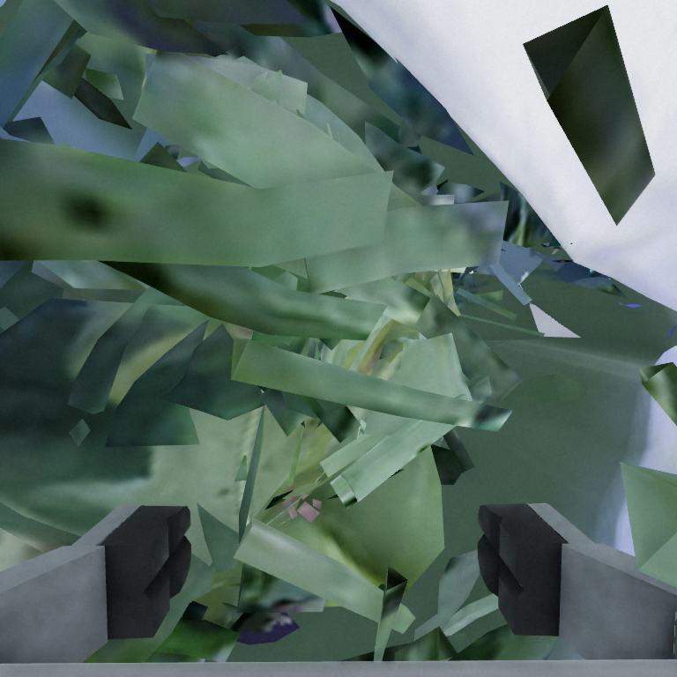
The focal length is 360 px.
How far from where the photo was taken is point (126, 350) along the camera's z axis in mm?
79

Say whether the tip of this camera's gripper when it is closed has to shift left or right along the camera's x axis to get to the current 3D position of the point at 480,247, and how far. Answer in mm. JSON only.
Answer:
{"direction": "right", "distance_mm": 25}

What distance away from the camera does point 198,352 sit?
7.8 centimetres

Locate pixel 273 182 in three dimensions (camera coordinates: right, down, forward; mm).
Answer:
(-12, -30, 69)

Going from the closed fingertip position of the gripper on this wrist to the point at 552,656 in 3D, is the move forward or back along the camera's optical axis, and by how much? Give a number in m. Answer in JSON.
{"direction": "forward", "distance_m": 0.044}

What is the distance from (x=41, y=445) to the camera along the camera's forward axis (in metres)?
0.082

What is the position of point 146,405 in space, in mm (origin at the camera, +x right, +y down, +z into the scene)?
(-41, 15, 77)

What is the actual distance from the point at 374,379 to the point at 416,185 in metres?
0.089

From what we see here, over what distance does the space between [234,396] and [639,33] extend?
5.61 inches

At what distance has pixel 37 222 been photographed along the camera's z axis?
0.033 meters

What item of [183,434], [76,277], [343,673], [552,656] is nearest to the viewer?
[343,673]

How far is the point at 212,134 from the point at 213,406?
58 mm

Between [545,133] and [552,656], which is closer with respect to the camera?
[545,133]

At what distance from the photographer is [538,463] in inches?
6.70

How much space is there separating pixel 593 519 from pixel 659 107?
0.146 metres

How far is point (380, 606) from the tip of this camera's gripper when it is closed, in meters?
0.021

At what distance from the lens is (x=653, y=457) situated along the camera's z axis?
0.423 ft

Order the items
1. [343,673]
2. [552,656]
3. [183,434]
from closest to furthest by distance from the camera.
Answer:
[343,673] < [183,434] < [552,656]

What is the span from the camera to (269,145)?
0.067 metres

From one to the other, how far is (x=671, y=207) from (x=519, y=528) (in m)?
0.149

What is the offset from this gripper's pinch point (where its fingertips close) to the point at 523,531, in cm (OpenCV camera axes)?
(3.7, -0.8, -1.5)

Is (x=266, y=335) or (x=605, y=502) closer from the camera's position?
(x=266, y=335)

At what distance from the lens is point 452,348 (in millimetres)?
98

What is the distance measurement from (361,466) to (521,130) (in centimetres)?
9.1

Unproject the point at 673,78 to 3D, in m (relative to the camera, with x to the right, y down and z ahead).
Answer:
(0.104, -0.080, 0.110)

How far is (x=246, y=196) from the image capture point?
4.1cm

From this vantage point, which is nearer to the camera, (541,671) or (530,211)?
(541,671)
